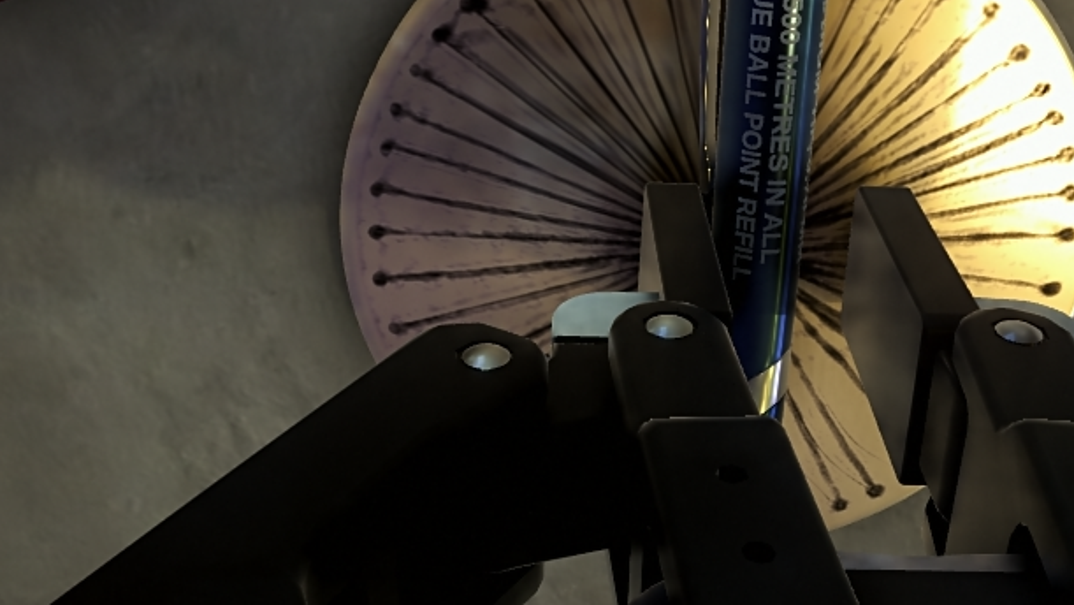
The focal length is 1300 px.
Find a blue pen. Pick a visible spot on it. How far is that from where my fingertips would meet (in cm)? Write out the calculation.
Where the fingertips would meet: at (772, 252), depth ≈ 17.4 cm
Blue pen: at (756, 204), depth ≈ 16.4 cm
Ahead = object depth - fingertip depth = 16.4 - 17.4 = -1.0 cm
Right of the fingertips ≈ -0.3 cm
Down from the fingertips ≈ -0.7 cm
Straight-line distance = sqrt(ahead^2 + right^2 + down^2) = sqrt((-1.0)^2 + (-0.3)^2 + (-0.7)^2) = 1.3 cm
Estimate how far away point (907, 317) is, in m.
0.143
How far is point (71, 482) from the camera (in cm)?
20.0
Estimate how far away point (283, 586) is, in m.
0.092
